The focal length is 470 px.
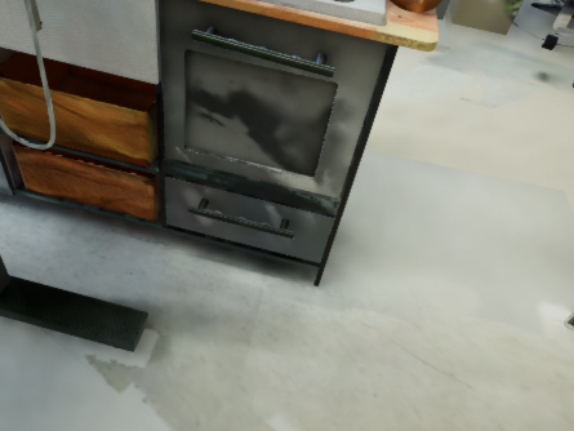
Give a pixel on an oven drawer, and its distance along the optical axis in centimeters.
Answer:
[196,201], 91.5 centimeters

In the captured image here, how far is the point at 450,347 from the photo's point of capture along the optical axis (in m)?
0.98

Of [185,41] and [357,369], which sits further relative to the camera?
[357,369]

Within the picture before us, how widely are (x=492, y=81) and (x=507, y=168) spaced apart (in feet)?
1.78

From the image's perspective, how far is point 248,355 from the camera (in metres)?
0.90

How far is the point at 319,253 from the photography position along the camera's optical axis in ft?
3.12

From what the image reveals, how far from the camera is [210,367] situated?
0.87 meters

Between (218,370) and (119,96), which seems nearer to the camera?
(218,370)

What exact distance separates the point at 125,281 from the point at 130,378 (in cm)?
20.5

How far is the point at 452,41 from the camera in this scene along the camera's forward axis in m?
2.02

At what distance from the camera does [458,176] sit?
4.498ft

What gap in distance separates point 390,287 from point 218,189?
1.462ft

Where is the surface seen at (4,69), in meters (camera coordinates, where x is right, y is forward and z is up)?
(-0.510, 0.833, 0.264)

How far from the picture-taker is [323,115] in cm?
74.4

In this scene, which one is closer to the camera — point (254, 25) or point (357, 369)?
point (254, 25)

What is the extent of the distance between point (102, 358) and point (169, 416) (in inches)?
6.37

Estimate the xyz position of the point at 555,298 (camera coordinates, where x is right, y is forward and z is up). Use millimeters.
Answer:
(611, 1108, -188)

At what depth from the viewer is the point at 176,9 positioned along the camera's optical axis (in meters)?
0.66
